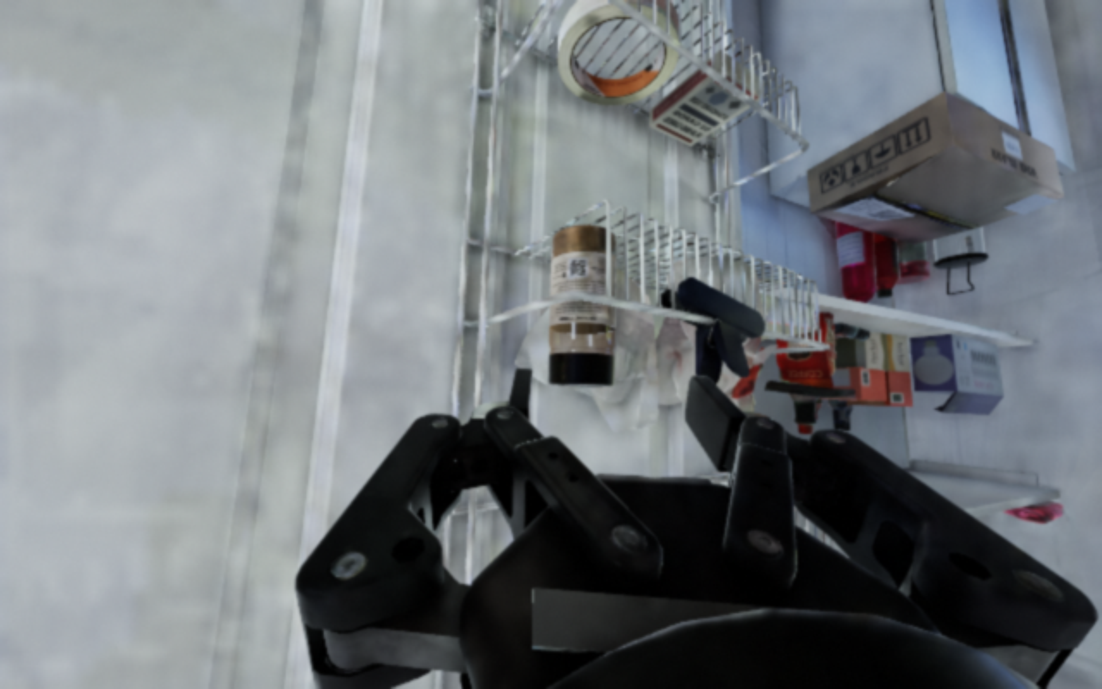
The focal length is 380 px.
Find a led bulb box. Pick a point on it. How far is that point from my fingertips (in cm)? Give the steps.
Where the fingertips would meet: pixel (607, 387), depth ≈ 17.3 cm
Led bulb box: pixel (944, 367), depth ≈ 88.5 cm
Ahead = object depth - fingertip depth = 88.5 - 17.3 = 71.2 cm
Right of the fingertips ≈ 88.0 cm
Down from the fingertips ≈ 3.5 cm
Distance = √(ahead² + right² + down²) = √(71.2² + 88.0² + 3.5²) = 113.3 cm
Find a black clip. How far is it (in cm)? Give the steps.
Location: (711, 352)
Opposite edges: (695, 366), (730, 296)
Size in pixels = √((730 - 695)² + (366 - 296)²) = 78 px
Real size ≈ 5.4 cm
Distance = focal length · real size / size in pixels = 380 · 5.4 / 78 = 26.3 cm
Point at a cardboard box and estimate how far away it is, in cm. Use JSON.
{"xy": [970, 180], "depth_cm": 80.3}
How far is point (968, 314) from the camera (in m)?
1.154
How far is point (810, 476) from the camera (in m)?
0.117
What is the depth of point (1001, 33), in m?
0.876
